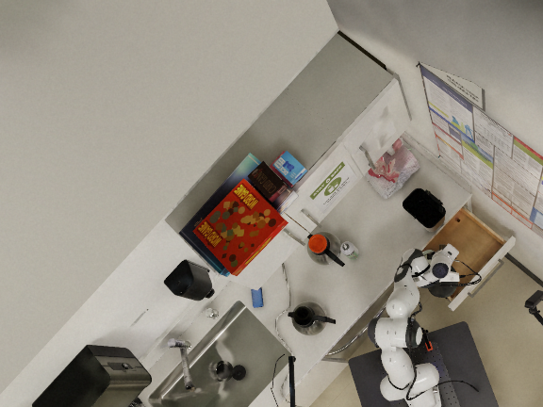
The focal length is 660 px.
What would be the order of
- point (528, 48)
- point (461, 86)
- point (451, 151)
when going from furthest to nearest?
point (451, 151)
point (461, 86)
point (528, 48)

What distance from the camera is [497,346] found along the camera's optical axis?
379.4 centimetres

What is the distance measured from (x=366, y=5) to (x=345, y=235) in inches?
58.37

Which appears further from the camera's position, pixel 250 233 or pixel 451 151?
pixel 451 151

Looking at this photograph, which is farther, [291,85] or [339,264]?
[339,264]

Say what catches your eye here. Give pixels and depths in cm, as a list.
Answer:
- red game box (247,208): 238.5 cm
- black landfill bin (425,205): 325.1 cm
- crumpled plastic bag (398,164): 326.2 cm
- steel coffee pot (328,259): 324.1 cm

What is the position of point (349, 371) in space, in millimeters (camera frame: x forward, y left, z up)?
(4021, -473, -1024)

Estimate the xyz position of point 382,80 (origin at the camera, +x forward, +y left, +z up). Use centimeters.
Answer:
(248.2, -41.7, 46.3)

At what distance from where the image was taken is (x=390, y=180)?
3.290 m

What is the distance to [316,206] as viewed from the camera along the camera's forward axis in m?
2.739

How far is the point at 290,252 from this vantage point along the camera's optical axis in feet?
9.469

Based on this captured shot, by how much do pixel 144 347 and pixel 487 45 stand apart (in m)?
2.325

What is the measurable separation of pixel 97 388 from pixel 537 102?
6.747 feet

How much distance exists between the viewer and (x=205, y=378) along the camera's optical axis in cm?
353.8

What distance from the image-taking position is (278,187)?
2371 millimetres

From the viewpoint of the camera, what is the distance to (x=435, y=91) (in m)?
2.276

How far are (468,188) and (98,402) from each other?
6.307ft

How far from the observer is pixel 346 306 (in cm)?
325.3
